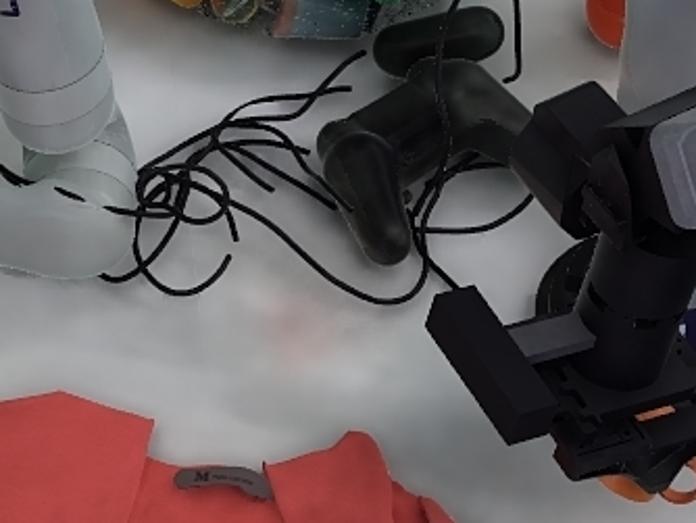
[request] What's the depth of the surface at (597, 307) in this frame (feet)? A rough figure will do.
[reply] 6 ft.
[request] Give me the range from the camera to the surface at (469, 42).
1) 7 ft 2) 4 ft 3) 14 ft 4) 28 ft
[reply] 1)
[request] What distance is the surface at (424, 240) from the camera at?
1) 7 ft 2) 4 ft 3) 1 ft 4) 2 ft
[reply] 1)
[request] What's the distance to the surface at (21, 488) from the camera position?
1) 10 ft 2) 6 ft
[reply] 2)
